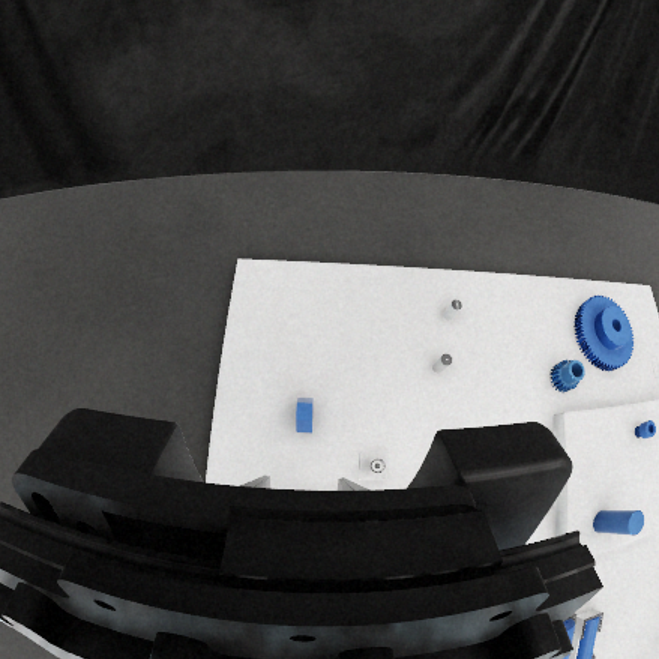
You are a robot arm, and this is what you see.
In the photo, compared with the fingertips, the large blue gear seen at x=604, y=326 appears higher.
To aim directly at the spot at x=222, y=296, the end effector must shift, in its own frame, up.
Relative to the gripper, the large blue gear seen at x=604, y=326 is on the right.
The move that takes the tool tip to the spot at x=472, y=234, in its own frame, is 13.6 cm right, 6.9 cm up and 18.3 cm forward.
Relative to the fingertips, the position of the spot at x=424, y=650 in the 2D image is lower.
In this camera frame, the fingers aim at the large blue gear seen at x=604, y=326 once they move up.
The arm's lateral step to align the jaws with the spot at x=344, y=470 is 2.3 cm right.
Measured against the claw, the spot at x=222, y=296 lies left.
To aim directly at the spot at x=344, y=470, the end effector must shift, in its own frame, down.
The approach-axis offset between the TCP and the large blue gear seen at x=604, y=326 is 9.3 cm.
